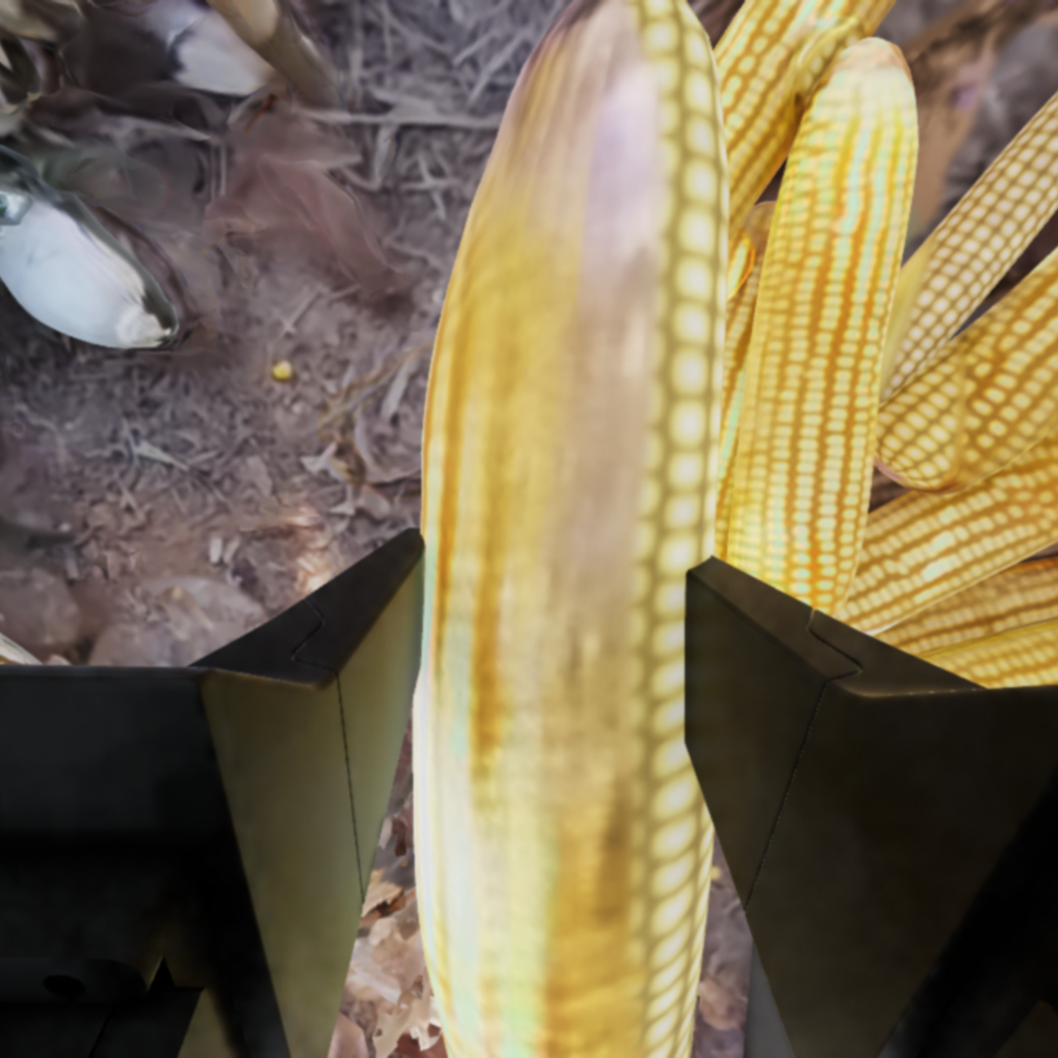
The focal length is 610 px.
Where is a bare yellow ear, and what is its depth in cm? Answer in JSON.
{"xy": [546, 576], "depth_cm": 8.4}
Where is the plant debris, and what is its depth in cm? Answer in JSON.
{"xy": [115, 59], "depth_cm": 28.4}
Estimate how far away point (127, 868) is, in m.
0.041
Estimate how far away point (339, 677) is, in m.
0.061
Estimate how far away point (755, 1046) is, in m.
0.456
